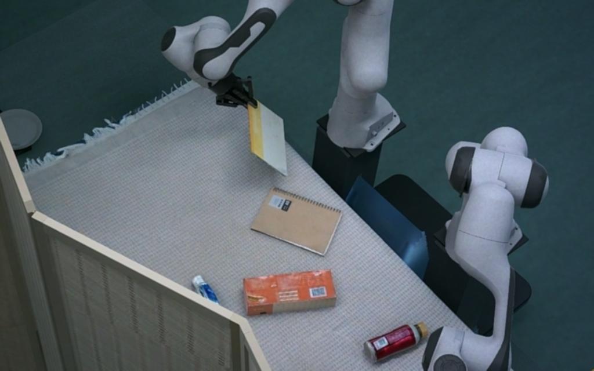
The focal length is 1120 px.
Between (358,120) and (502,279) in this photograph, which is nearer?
(502,279)

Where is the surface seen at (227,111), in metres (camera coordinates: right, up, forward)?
(-0.205, 0.217, 3.275)

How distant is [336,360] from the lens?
2818 millimetres

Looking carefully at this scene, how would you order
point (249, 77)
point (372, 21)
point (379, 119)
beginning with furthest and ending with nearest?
point (379, 119)
point (249, 77)
point (372, 21)

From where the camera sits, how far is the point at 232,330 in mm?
1818

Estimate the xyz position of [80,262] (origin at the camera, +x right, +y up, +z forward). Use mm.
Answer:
(-374, -133, 1933)

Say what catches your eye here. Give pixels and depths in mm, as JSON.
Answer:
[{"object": "red bottle", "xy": [404, 336], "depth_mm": 2807}, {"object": "orange box", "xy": [283, 291], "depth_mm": 2864}, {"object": "brown spiral notebook", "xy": [312, 228], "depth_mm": 3040}]

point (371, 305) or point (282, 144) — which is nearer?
point (371, 305)

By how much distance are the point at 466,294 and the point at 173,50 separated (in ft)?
3.418

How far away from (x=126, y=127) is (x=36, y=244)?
127.9cm

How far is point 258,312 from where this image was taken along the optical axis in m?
2.867

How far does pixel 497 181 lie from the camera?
240.2 centimetres

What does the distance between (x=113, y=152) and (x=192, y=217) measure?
1.039 ft

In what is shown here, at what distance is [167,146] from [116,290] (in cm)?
127.5

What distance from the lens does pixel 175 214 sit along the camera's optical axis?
3.048 m

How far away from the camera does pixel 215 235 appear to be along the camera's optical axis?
301.5cm

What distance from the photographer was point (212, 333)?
188.0 centimetres

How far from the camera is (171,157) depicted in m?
3.160
